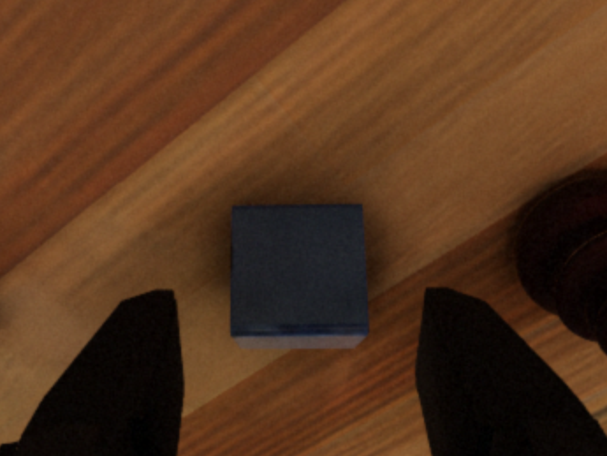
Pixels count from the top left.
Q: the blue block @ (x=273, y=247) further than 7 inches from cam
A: No.
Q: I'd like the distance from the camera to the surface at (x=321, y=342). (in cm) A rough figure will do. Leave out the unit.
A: 14
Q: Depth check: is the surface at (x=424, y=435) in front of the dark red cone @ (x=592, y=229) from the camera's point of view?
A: No.
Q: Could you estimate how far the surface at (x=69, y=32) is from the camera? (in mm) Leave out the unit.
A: 116
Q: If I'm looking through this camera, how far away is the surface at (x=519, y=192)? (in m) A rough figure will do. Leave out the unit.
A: 0.14
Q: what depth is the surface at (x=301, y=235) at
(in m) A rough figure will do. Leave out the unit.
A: 0.13
